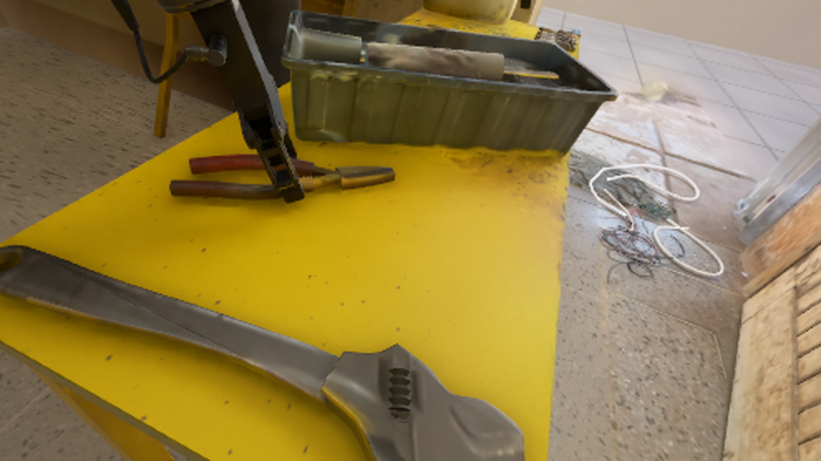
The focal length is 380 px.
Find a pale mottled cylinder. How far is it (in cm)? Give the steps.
Location: (408, 60)
Opposite edges: (365, 55), (503, 68)
Size in pixels = sqrt((503 - 365)^2 + (68 - 55)^2) = 139 px
Physical size: about 13.6 cm
Distance from the camera = focal length * physical size / size in pixels = 380 * 13.6 / 139 = 37.2 cm
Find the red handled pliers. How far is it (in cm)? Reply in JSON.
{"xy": [364, 176], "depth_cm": 35.8}
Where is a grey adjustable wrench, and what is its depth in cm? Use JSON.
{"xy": [408, 448], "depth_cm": 18.3}
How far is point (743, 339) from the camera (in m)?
1.01
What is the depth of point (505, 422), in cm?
19.7
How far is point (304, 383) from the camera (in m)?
0.20
